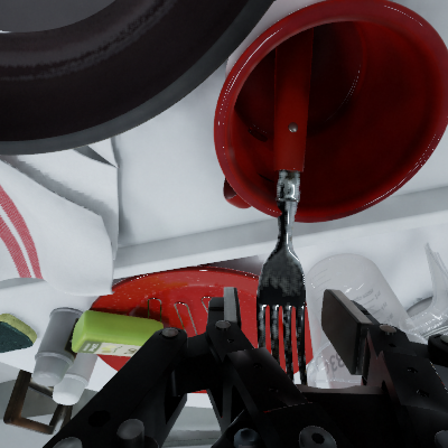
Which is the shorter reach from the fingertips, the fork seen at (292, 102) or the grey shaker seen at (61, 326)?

The fork

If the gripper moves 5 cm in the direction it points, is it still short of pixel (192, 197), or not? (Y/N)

Y

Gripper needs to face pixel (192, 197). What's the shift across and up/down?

Left: 4.9 cm / up: 4.3 cm

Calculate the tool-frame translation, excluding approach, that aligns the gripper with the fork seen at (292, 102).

Right: 0.6 cm / up: 9.9 cm

